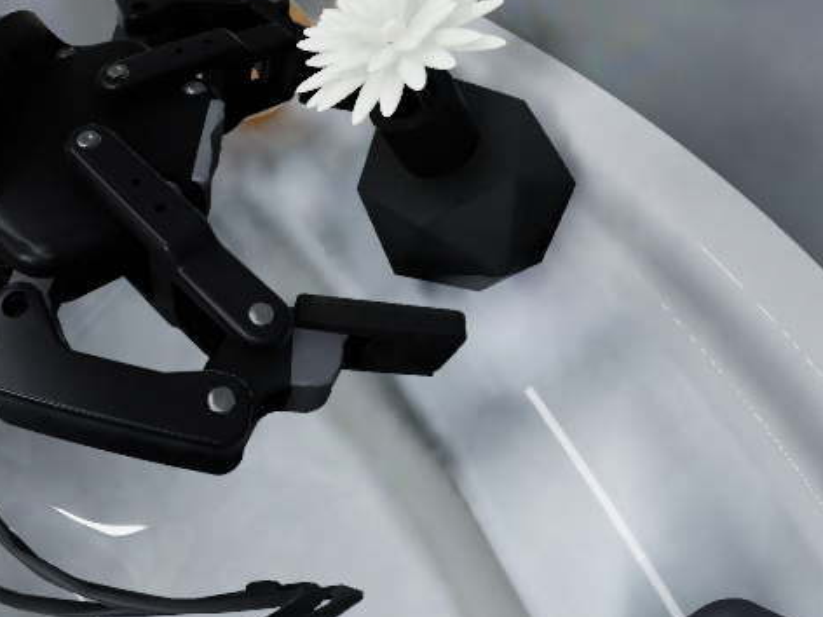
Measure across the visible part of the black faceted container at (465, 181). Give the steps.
Real span ≈ 5.5 cm
Opposite edges: (366, 161), (568, 202)
Apparent span = √((568 - 366)² + (202 - 161)²) = 206 px
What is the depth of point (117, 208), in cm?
10.2
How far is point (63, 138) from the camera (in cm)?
11.3
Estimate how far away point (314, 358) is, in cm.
10.3
